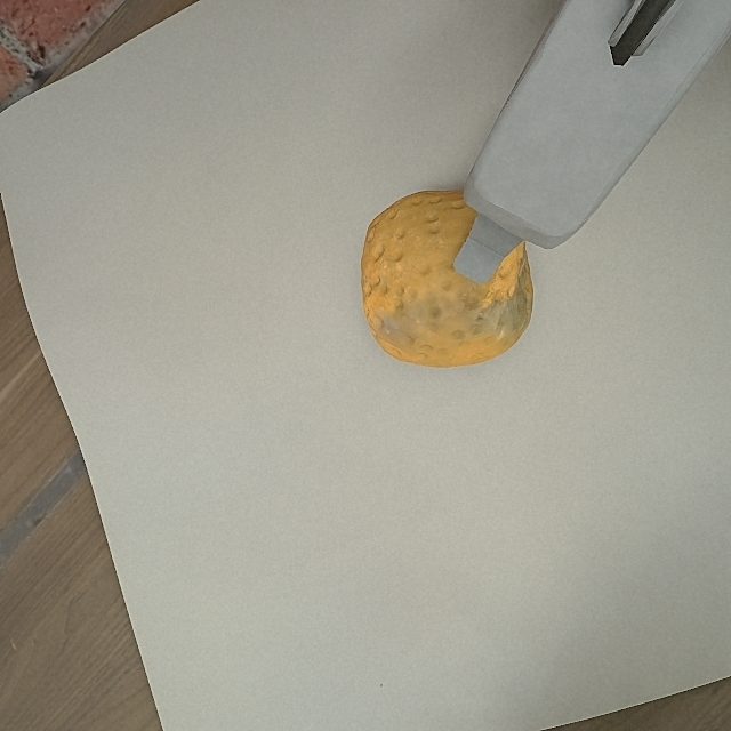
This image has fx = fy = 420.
Please tell me the depth of the spot at pixel (522, 569) as seen from the camera. (in cm) Just the number.
=> 28.4
Ranking the spot at pixel (189, 118) and the spot at pixel (398, 589) by distance from the camera, which comes out farther?
=> spot at pixel (189, 118)
Depth reading at the spot at pixel (577, 217)? (in cm) Just the number.
=> 11.5
50 cm: is the spot at pixel (46, 610) farther than that from the camera? Write 1 for yes and 0 for no.
=> 0
Report the depth value at the spot at pixel (313, 334). (in cm) Just the number.
=> 32.3
Tell me if the spot at pixel (685, 131) is nearer to the camera than 50 cm. Write 1 for yes and 0 for no.
=> 1
